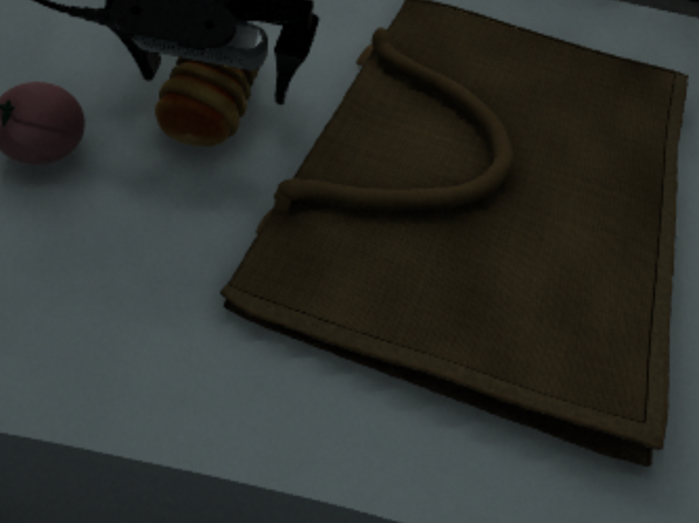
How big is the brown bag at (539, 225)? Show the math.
Actual size ~ 28.3 cm
Endpoints: (314, 142), (673, 275)
Apparent size = sqrt((673 - 314)**2 + (275 - 142)**2) = 383 px
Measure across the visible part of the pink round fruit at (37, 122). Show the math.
Actual size ~ 5.9 cm
Endpoints: (37, 82), (37, 165)
Apparent size = 165 - 82 = 83 px
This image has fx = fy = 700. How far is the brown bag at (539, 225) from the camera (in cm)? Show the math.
Distance = focal length * actual size / apparent size = 700 * 28.3 / 383 = 51.7 cm
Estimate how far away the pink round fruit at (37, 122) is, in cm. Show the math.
Distance = focal length * actual size / apparent size = 700 * 5.9 / 83 = 49.8 cm
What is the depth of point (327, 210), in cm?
50.4
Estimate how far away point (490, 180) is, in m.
0.523
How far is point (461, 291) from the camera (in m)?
0.469
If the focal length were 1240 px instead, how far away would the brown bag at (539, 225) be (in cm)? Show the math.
Distance = focal length * actual size / apparent size = 1240 * 28.3 / 383 = 91.6 cm
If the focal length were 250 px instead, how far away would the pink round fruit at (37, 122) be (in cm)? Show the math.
Distance = focal length * actual size / apparent size = 250 * 5.9 / 83 = 17.8 cm
